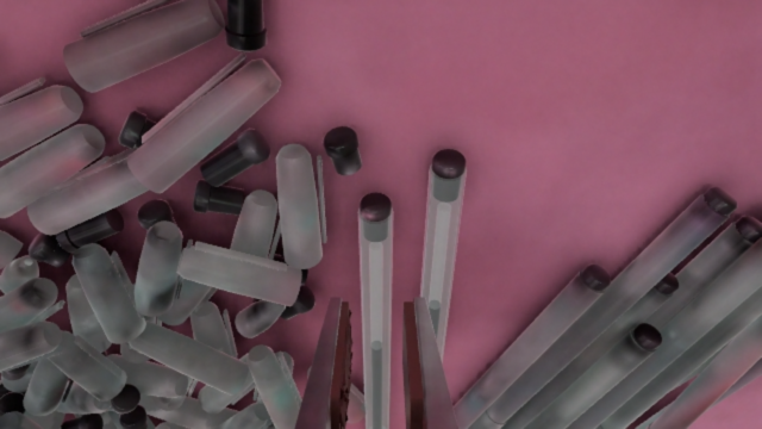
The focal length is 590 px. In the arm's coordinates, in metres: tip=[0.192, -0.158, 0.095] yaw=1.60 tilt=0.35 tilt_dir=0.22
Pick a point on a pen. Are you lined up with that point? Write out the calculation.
Pen: pixel (723, 256)
Going straight down, the gripper lands at: (376, 311)
Gap right in the image ~ 0.104 m
Gap up in the image ~ 0.014 m
Image right, in the arm's axes = (cos(yaw), sin(yaw)) = (cos(1.60), sin(1.60)) = (-0.029, 1.000)
Image up, in the arm's axes = (-sin(yaw), cos(yaw)) = (-1.000, -0.029)
Move = gap right * image right + gap up * image up = 0.104 * (-0.029, 1.000) + 0.014 * (-1.000, -0.029) = (-0.017, 0.104) m
Goal = tip + move = (0.192, -0.158) + (-0.017, 0.104) = (0.175, -0.054) m
Length of the move = sqrt((-0.017)**2 + 0.104**2) = 0.105 m
Lined up (within 0.02 m)? 0.105 >= 0.02, so no
